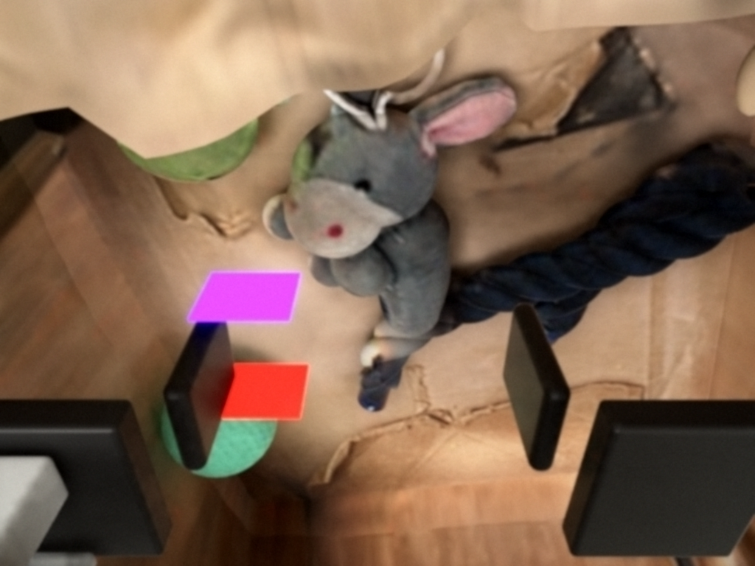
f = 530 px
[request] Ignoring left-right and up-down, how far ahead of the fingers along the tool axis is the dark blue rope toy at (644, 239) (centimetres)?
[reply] roughly 5.5cm
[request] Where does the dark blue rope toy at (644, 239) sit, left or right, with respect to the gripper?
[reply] right
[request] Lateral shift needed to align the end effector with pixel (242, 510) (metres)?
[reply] 0.062m to the left
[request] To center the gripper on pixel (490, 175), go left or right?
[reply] right
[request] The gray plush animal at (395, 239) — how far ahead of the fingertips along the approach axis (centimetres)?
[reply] roughly 5.3cm
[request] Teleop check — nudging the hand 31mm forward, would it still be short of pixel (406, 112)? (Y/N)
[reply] Y
